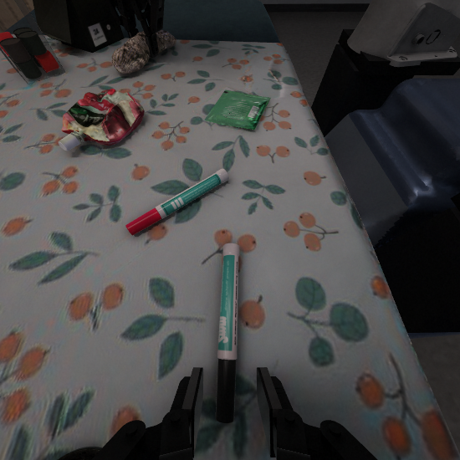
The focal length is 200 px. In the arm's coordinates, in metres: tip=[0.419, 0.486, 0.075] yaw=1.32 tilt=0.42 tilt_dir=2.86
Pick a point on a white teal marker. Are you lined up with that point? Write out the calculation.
White teal marker: at (227, 343)
Where the gripper would land: (228, 380)
Gap right in the picture ~ -0.001 m
Gap up in the picture ~ 0.024 m
Picture right, in the arm's axes = (cos(yaw), sin(yaw)) = (cos(1.32), sin(1.32)) = (0.248, 0.969)
Picture up, in the arm's axes = (-sin(yaw), cos(yaw)) = (-0.969, 0.248)
Move = gap right * picture right + gap up * picture up = -0.001 * (0.248, 0.969) + 0.024 * (-0.969, 0.248) = (-0.024, 0.005) m
Goal = tip + move = (0.419, 0.486) + (-0.024, 0.005) = (0.395, 0.491) m
Distance to move = sqrt((-0.024)**2 + 0.005**2) = 0.025 m
Lined up (within 0.02 m)? 0.025 >= 0.02, so no
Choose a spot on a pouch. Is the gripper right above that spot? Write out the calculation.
Pouch: at (98, 125)
Where the gripper would land: (228, 380)
Gap right in the picture ~ -0.188 m
Gap up in the picture ~ 0.296 m
Picture right, in the arm's axes = (cos(yaw), sin(yaw)) = (cos(1.32), sin(1.32)) = (0.248, 0.969)
Picture up, in the arm's axes = (-sin(yaw), cos(yaw)) = (-0.969, 0.248)
Move = gap right * picture right + gap up * picture up = -0.188 * (0.248, 0.969) + 0.296 * (-0.969, 0.248) = (-0.333, -0.109) m
Goal = tip + move = (0.419, 0.486) + (-0.333, -0.109) = (0.086, 0.377) m
Distance to move = sqrt((-0.333)**2 + (-0.109)**2) = 0.350 m
Lined up (within 0.02 m)? 0.350 >= 0.02, so no
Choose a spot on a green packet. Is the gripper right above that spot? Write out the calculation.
Green packet: at (242, 104)
Where the gripper would land: (228, 380)
Gap right in the picture ~ 0.029 m
Gap up in the picture ~ 0.379 m
Picture right, in the arm's axes = (cos(yaw), sin(yaw)) = (cos(1.32), sin(1.32)) = (0.248, 0.969)
Picture up, in the arm's axes = (-sin(yaw), cos(yaw)) = (-0.969, 0.248)
Move = gap right * picture right + gap up * picture up = 0.029 * (0.248, 0.969) + 0.379 * (-0.969, 0.248) = (-0.360, 0.122) m
Goal = tip + move = (0.419, 0.486) + (-0.360, 0.122) = (0.059, 0.608) m
Distance to move = sqrt((-0.360)**2 + 0.122**2) = 0.380 m
Lined up (within 0.02 m)? 0.380 >= 0.02, so no
